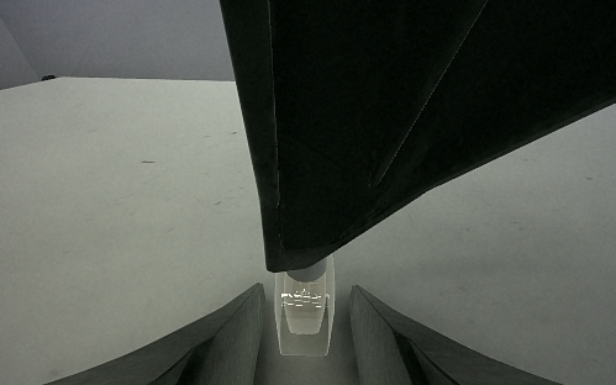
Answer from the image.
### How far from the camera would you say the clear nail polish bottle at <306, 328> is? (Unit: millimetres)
77

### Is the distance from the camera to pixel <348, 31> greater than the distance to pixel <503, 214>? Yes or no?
No.

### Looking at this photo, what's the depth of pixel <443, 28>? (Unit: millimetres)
25

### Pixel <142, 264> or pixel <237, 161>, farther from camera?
pixel <237, 161>

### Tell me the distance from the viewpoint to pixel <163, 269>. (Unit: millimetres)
122

